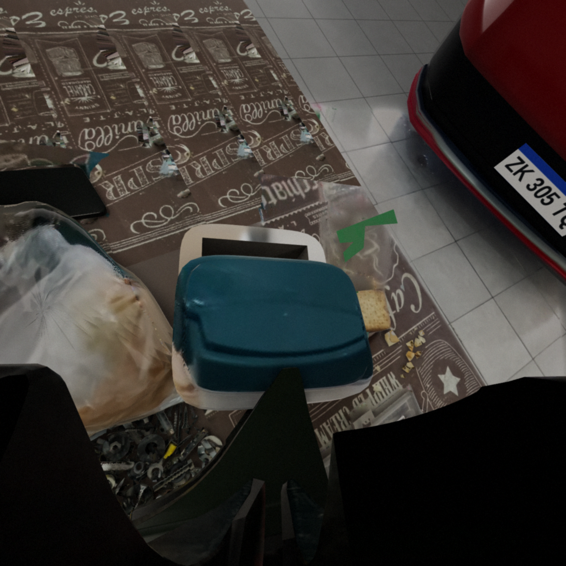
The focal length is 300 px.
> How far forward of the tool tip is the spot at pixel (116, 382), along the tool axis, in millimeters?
130 mm.
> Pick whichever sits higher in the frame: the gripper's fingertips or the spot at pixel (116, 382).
The spot at pixel (116, 382) is higher in the frame.
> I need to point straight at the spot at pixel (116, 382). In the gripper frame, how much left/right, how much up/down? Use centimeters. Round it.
To center the spot at pixel (116, 382) on the tool axis, the gripper moves 13 cm to the left and 5 cm down.
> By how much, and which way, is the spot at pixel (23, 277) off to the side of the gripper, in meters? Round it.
Something like 0.22 m to the left.
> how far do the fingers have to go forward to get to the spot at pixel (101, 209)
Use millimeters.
286 mm from the fingertips.
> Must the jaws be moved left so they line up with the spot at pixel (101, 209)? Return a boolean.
True
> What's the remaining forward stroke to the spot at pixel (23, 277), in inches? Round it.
About 7 in, forward only.
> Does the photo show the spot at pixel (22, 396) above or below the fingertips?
The spot at pixel (22, 396) appears above the fingertips in the photo.
